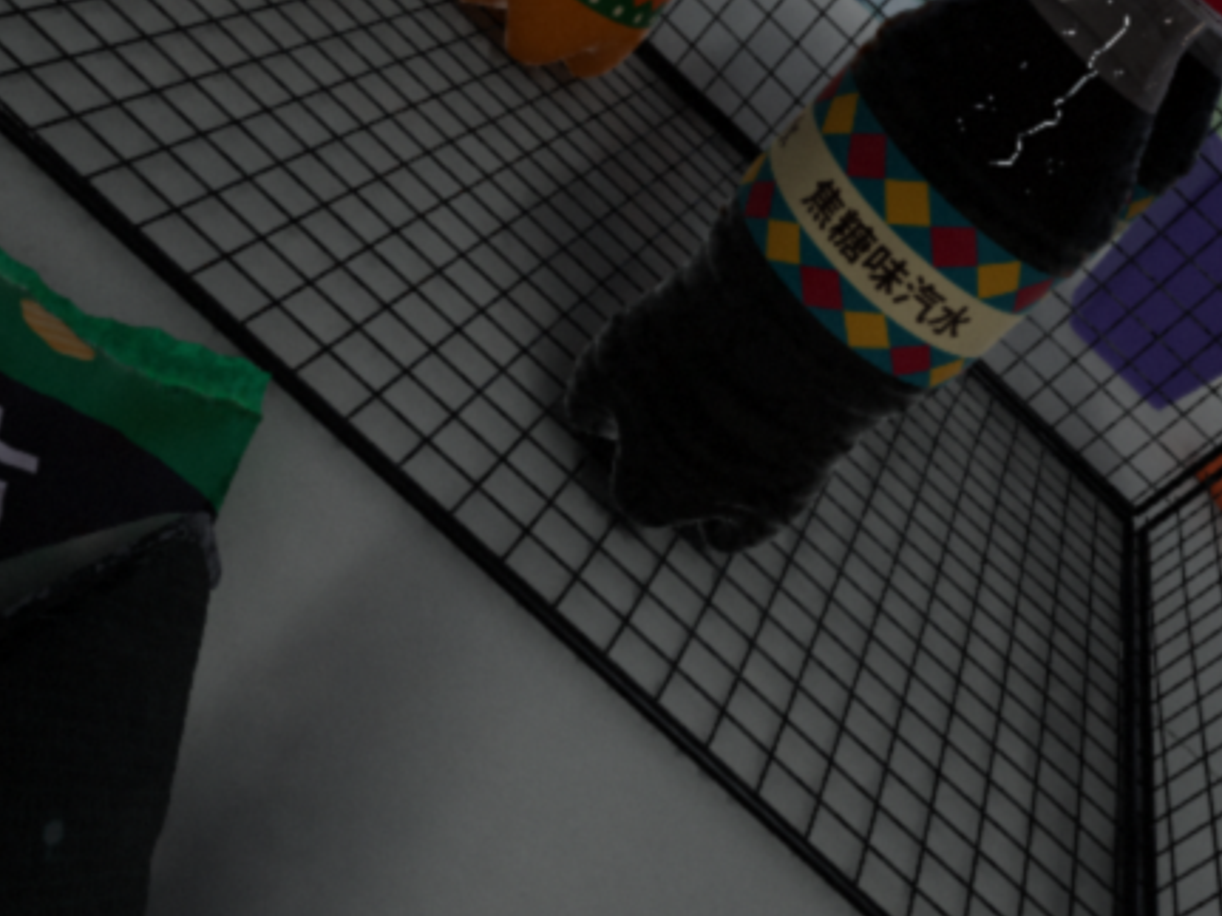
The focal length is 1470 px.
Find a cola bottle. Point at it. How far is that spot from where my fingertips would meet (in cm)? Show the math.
Where the fingertips would meet: at (763, 527), depth ≈ 10.4 cm
Cola bottle: at (973, 86), depth ≈ 24.1 cm
Forward = object depth − fingertip depth = 24.1 − 10.4 = 13.7 cm
Right of the fingertips ≈ 4.7 cm
Down from the fingertips ≈ -6.6 cm
Distance = √(forward² + right² + down²) = √(13.7² + 4.7² + (-6.6)²) = 15.9 cm
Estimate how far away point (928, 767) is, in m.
0.317
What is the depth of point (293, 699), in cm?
21.6
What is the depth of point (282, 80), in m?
0.327
